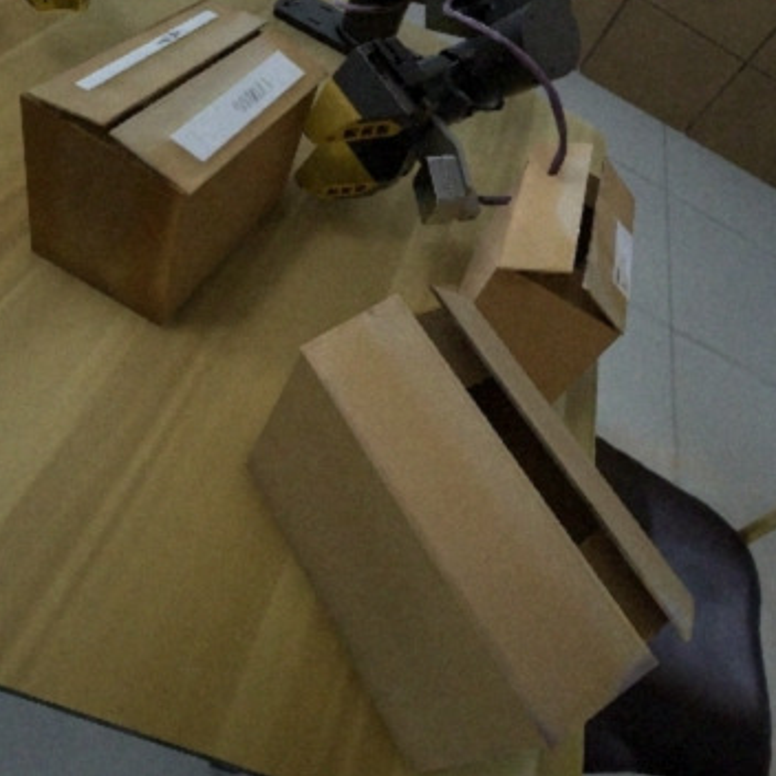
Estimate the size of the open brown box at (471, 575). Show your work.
Real size: about 18.9 cm
Edge pixels: (301, 346), (581, 724)
Size in pixels = sqrt((581 - 301)^2 + (724 - 346)^2) = 470 px
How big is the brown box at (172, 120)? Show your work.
Real size: about 21.4 cm
Edge pixels: (44, 259), (266, 20)
Size in pixels = sqrt((266 - 44)^2 + (259 - 20)^2) = 326 px
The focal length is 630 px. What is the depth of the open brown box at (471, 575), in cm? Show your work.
Depth = focal length * real size / size in pixels = 630 * 18.9 / 470 = 25.3 cm
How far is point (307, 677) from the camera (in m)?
0.329
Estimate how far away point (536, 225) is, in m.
0.428
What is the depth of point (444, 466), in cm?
26.9
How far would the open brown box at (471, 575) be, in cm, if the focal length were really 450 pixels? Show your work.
Depth = focal length * real size / size in pixels = 450 * 18.9 / 470 = 18.1 cm
